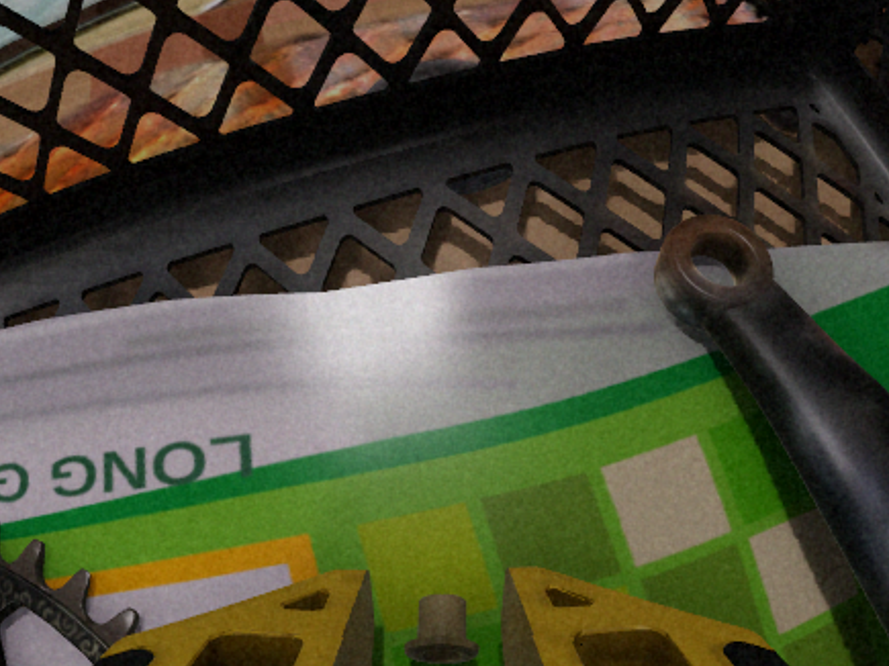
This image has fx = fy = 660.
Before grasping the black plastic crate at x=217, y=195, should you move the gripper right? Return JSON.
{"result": false}
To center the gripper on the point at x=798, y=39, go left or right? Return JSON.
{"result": "right"}
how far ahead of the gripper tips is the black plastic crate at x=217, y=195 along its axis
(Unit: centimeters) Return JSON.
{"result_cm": 7.8}
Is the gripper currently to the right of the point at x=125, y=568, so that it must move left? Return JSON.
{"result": true}
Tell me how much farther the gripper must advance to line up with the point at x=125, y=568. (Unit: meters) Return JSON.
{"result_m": 0.012}
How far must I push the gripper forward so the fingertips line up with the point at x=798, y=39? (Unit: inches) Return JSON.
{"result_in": 4.2}
